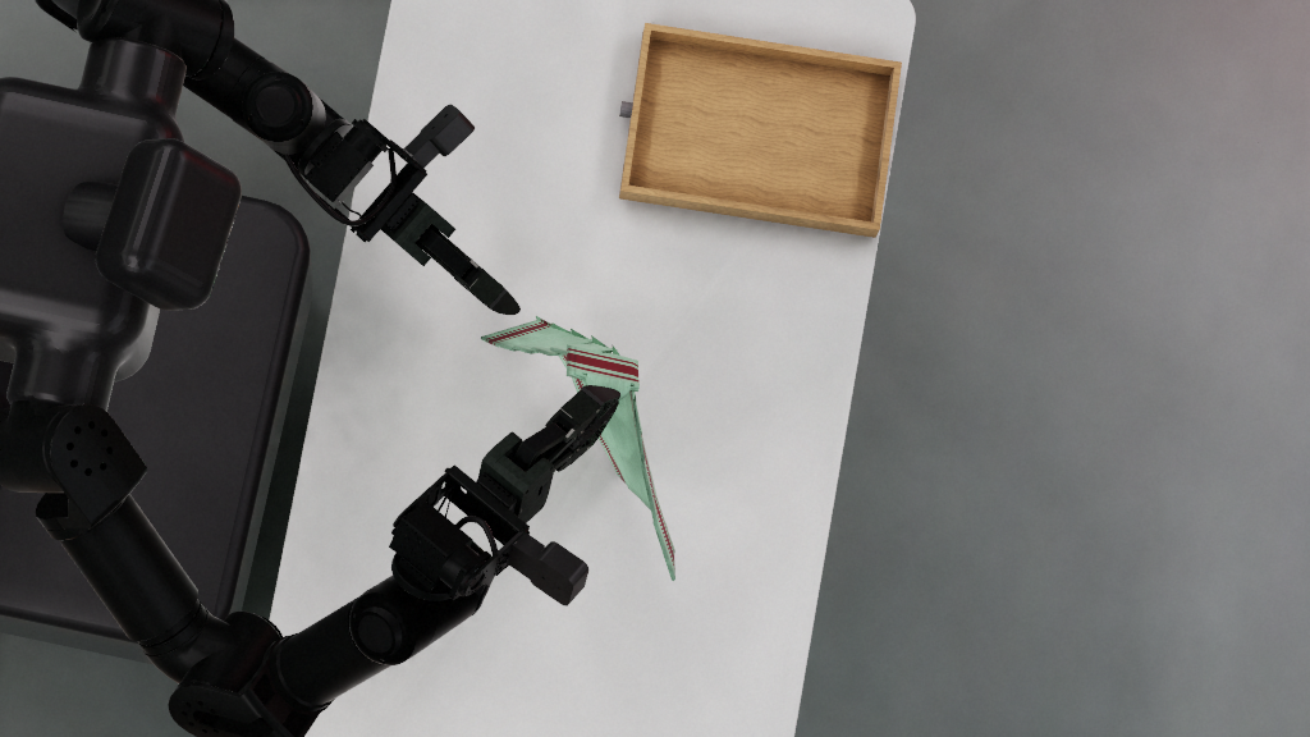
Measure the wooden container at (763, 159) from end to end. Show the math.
Physical size ≈ 31.3 cm
Edges: (620, 109), (890, 150)
Size in pixels = √((890 - 620)² + (150 - 109)²) = 273 px
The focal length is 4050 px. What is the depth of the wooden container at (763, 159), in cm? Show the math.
Distance = focal length · physical size / size in pixels = 4050 · 31.3 / 273 = 464.3 cm
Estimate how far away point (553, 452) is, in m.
3.955
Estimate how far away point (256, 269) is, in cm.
505.8
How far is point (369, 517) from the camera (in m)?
4.542
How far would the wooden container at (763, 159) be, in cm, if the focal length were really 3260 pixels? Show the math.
Distance = focal length · physical size / size in pixels = 3260 · 31.3 / 273 = 373.8 cm
